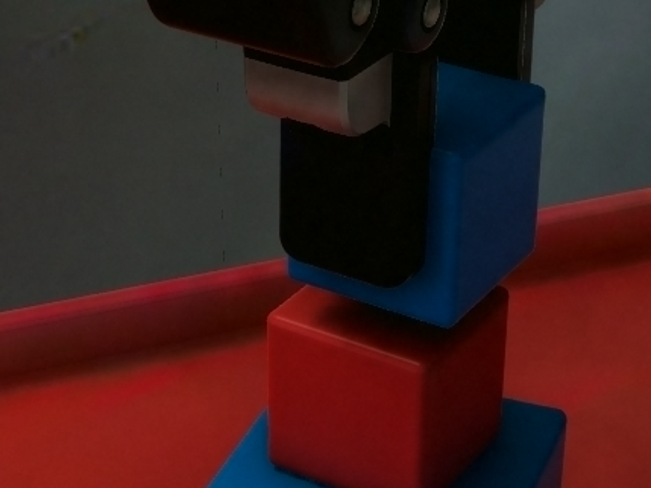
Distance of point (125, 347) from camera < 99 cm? yep
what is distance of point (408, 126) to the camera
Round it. Roughly 25 cm from the viewpoint.
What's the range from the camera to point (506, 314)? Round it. About 30 cm.
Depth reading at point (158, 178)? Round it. Roughly 113 cm from the viewpoint.
